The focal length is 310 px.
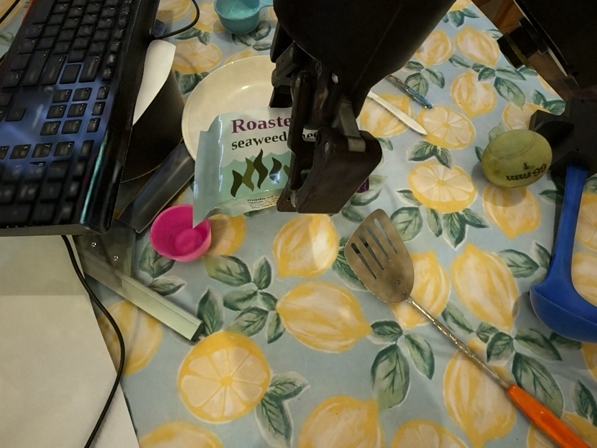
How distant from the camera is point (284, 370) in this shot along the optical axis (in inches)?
11.64

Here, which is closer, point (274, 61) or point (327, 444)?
point (274, 61)

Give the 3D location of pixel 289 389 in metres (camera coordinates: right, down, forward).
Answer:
(-0.008, 0.154, 0.289)

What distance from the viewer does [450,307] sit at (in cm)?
32.5

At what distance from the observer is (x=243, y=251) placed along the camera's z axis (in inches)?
13.52

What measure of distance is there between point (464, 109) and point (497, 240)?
198 millimetres

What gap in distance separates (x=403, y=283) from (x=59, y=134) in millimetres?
352

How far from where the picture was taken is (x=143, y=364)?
0.29 metres

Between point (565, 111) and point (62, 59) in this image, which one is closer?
point (62, 59)

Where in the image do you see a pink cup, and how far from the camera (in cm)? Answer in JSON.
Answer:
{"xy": [175, 237], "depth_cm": 34.5}

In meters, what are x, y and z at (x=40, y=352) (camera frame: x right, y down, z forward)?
(-0.238, 0.119, 0.288)

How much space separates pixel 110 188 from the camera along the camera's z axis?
0.26 m

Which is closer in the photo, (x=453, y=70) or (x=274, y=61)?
(x=274, y=61)

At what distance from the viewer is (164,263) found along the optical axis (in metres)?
0.34

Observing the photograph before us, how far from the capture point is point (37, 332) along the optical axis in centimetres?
29.3

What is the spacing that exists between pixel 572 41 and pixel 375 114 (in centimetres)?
32.7

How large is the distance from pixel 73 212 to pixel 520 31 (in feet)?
0.98

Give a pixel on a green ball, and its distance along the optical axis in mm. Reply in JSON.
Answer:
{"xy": [524, 165], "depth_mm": 335}

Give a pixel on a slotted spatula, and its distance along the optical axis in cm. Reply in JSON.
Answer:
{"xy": [391, 282], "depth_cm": 32.1}

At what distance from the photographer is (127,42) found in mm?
319
